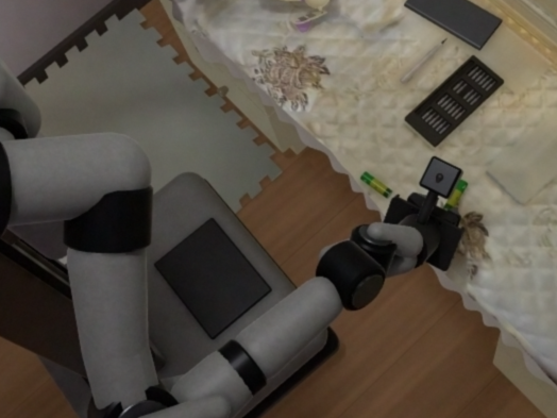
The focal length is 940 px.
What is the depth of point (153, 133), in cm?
220.0
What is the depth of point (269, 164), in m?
2.134
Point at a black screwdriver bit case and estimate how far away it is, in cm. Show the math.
Pixel: (431, 137)
Endpoints: (418, 133), (488, 68)
Span in the image = √((488 − 418)² + (133 − 68)²) = 96 px
True span ≈ 14.8 cm
Depth = focal length × true span ÷ span in the image = 940 × 14.8 ÷ 96 = 144.9 cm
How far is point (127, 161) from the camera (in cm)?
92.4
